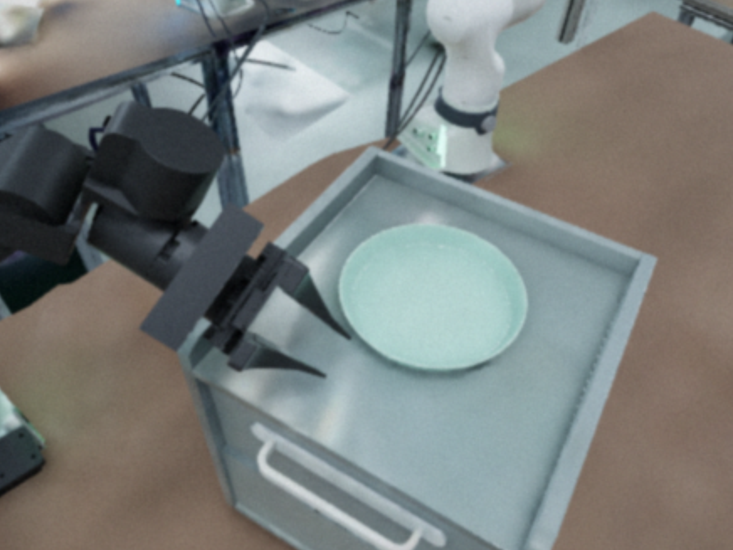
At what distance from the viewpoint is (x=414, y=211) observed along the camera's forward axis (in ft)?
2.32

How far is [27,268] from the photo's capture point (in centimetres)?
180.7

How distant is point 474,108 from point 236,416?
2.626 ft

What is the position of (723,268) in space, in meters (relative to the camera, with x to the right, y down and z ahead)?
(0.668, -0.013, 1.124)

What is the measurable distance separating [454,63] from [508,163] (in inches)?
11.31

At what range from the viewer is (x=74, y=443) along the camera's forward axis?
0.86 metres

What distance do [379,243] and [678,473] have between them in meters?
0.57

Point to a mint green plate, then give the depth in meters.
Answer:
(469, 320), 0.599 meters

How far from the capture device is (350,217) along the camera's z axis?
0.70 m

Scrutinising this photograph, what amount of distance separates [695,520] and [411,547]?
0.50m

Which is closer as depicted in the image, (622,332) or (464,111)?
(622,332)

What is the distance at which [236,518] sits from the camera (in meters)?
0.80

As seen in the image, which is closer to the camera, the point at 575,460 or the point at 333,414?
the point at 575,460

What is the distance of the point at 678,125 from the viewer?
143.4 cm

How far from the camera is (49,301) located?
101.7 cm

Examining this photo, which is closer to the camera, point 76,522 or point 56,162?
point 56,162

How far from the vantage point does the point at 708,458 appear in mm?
870

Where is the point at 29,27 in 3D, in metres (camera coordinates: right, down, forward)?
(-0.857, -0.630, 1.568)
